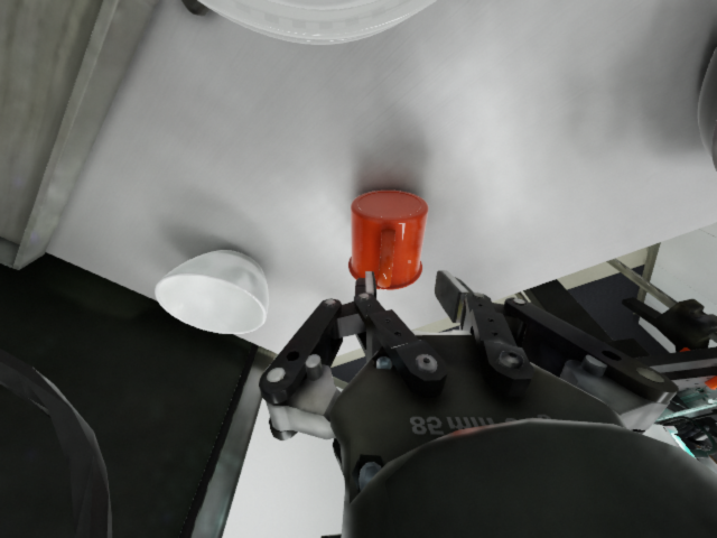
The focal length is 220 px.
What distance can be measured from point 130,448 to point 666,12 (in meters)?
0.777

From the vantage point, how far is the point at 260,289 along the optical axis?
0.935 ft

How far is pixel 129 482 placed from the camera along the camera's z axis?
328mm

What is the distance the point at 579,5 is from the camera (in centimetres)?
15.7

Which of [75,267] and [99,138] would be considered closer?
[99,138]

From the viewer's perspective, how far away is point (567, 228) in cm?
28.9

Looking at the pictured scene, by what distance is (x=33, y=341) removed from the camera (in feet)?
1.028

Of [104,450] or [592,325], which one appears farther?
[592,325]

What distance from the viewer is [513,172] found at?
9.39 inches

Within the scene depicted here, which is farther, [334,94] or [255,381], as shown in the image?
[255,381]

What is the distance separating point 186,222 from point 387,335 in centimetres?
31.8

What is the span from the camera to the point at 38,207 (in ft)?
0.750

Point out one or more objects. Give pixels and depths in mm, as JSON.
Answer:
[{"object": "white bowl", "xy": [236, 283], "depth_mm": 255}, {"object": "red mug", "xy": [400, 221], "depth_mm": 192}]

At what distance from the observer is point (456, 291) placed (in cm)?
12.9

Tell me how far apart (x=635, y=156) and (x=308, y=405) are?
1.256ft

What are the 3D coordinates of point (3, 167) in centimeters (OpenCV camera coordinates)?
(-37.4, -10.7, 22.8)

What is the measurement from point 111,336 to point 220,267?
1.040ft

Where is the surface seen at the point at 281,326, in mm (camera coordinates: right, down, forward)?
(-162, 122, 457)
